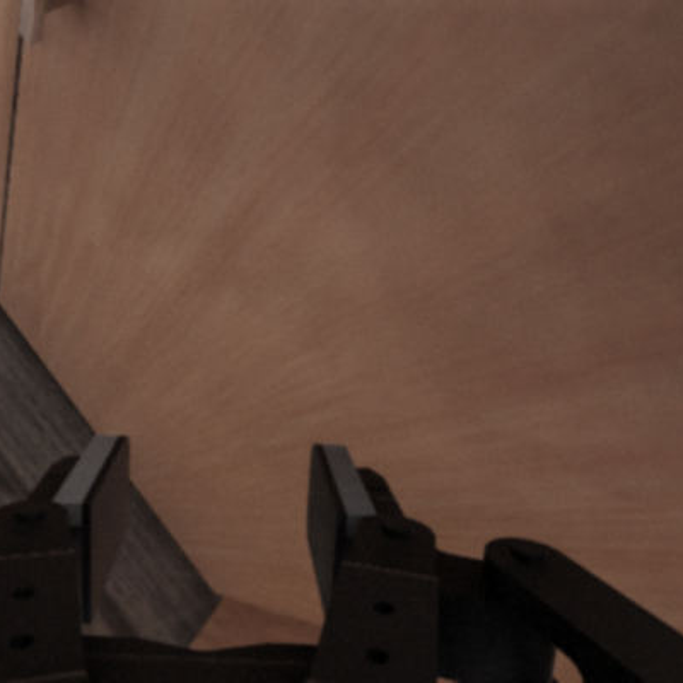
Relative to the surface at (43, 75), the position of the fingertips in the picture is lower.
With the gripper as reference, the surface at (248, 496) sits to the right.
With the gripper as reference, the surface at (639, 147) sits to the right.
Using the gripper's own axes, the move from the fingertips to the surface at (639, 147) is 0.100 m right, 0.072 m up and 0.037 m forward.
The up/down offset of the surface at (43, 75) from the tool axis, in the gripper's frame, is 0.125 m up.
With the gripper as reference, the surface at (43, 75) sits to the left.
